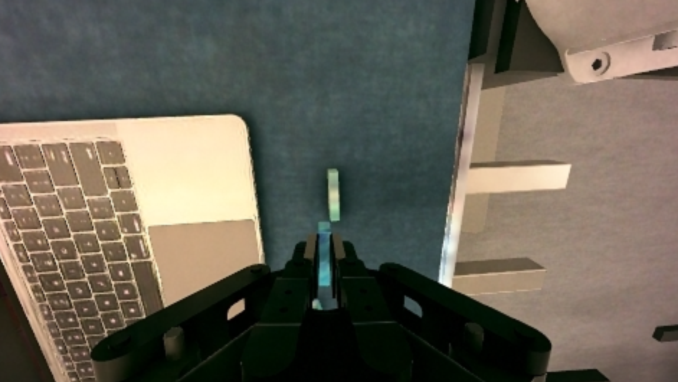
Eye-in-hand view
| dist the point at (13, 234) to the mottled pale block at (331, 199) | 25.1 centimetres |
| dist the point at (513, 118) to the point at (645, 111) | 56.3 centimetres |
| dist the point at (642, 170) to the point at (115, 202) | 176.2 centimetres |
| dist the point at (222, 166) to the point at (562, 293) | 168.3 centimetres |
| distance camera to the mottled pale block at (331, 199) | 20.6 centimetres |
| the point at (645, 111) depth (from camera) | 106.0 centimetres |
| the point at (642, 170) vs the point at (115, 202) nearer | the point at (115, 202) |
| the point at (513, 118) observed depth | 100.2 centimetres |
